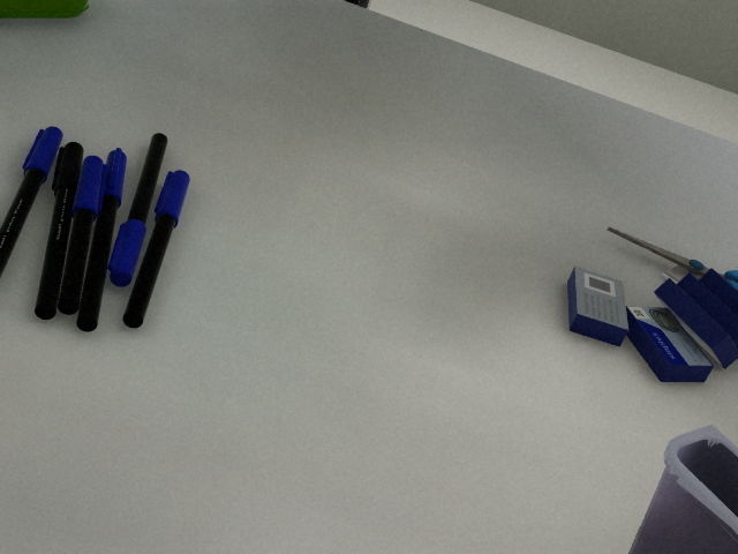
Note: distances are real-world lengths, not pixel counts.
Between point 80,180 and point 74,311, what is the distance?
92 millimetres

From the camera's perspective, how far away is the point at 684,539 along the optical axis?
0.403 m

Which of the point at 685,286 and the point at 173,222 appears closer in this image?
the point at 173,222

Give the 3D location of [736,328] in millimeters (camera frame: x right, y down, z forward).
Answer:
(204, 28, 648)

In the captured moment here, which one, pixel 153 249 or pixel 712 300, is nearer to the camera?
pixel 153 249

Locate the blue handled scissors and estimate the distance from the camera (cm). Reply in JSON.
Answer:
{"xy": [691, 266], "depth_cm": 72.3}

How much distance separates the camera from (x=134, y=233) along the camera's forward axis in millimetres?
572

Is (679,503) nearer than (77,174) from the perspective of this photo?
Yes

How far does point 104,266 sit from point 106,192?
6.0 centimetres

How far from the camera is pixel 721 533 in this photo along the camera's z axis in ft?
1.280

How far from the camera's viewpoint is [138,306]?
531 mm

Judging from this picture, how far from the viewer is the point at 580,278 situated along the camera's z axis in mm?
663

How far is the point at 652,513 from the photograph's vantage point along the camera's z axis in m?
0.415

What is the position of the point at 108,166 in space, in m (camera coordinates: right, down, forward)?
(-0.137, -0.058, 0.617)

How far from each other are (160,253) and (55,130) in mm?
112

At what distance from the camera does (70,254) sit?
545mm

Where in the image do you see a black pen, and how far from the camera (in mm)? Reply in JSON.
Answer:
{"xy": [30, 193], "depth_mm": 578}

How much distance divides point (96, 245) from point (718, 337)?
0.332m

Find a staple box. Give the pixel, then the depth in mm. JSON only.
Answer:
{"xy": [677, 302], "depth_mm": 653}

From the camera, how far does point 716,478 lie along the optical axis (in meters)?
0.424
